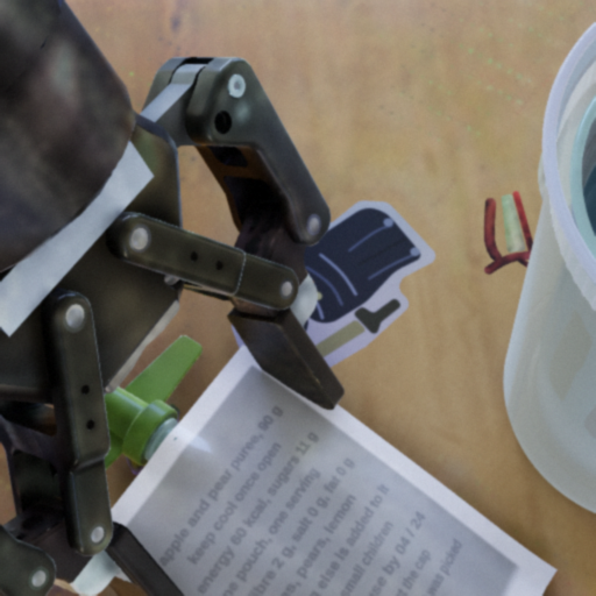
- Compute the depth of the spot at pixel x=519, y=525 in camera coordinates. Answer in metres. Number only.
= 0.438
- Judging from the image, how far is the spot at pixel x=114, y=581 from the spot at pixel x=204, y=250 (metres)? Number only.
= 0.093
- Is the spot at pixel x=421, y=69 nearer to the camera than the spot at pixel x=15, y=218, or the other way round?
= spot at pixel x=15, y=218
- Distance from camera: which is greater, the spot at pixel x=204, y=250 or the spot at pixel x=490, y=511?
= spot at pixel x=490, y=511
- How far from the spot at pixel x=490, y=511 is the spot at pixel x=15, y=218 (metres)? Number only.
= 0.196
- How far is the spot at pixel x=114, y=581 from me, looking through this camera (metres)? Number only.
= 0.386
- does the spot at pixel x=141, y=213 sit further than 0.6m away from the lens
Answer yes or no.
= no
